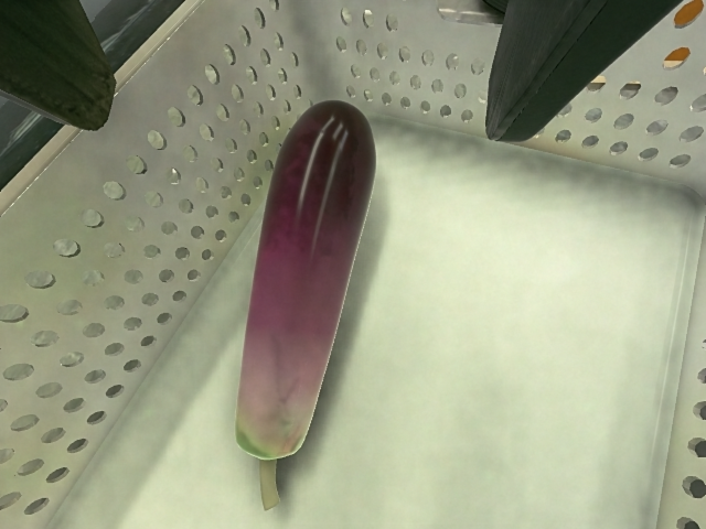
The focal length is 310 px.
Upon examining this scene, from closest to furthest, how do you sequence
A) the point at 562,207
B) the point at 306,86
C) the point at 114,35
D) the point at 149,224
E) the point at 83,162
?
the point at 83,162 < the point at 149,224 < the point at 562,207 < the point at 306,86 < the point at 114,35

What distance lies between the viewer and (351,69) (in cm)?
16.0

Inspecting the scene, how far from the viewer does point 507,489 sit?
104 millimetres

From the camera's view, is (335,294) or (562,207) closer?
(335,294)

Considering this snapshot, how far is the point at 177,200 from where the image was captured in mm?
122

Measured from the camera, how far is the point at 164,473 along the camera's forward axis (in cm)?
12.3

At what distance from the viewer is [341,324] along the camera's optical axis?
0.134 meters

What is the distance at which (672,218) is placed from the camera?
0.129 meters

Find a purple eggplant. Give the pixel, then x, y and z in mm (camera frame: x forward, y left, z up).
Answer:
(301, 332), at (107, 18, -24)

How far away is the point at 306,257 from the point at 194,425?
0.087 metres

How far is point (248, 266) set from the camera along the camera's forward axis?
0.506ft

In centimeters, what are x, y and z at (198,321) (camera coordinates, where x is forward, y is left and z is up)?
(14.7, 7.4, -2.7)

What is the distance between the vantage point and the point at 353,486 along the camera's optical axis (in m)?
0.110

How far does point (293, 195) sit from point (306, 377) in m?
0.067

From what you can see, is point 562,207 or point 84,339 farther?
point 562,207

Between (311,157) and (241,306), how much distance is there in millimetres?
77

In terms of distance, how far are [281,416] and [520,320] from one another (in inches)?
3.82

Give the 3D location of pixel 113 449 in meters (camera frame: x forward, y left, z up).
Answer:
(0.131, 0.102, -0.078)
